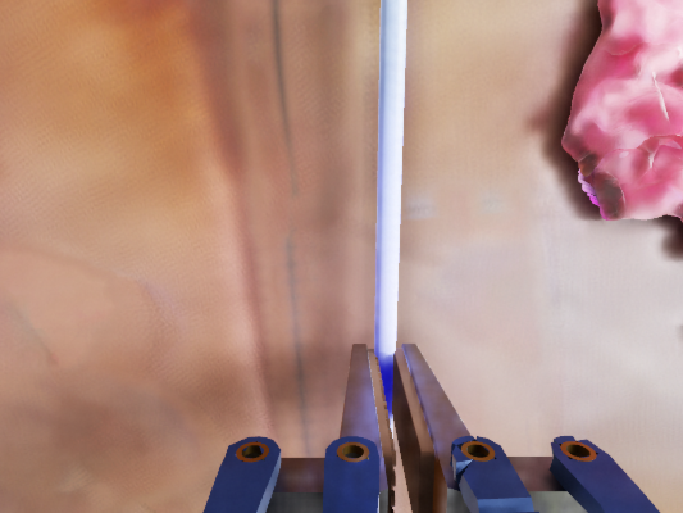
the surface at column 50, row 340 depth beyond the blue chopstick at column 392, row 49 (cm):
3.7
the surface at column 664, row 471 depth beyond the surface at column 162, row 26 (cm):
3.4
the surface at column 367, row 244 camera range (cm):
15.9
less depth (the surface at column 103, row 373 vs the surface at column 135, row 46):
surface at column 135, row 46
